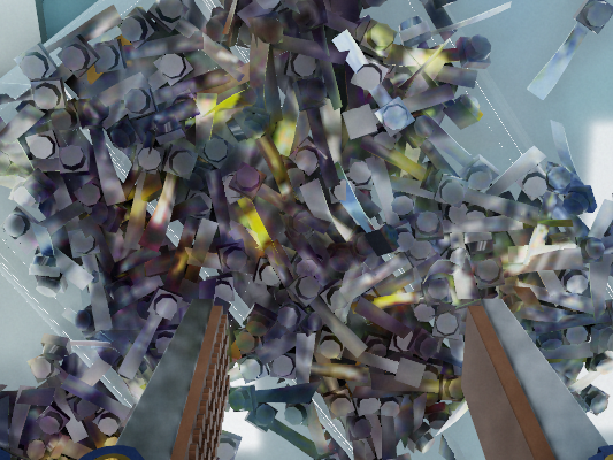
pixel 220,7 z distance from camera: 0.19 metres.
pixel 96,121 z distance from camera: 0.20 metres.
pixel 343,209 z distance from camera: 0.21 metres.
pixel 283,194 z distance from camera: 0.20 metres.
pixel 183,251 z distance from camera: 0.21 metres.
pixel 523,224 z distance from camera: 0.21 metres.
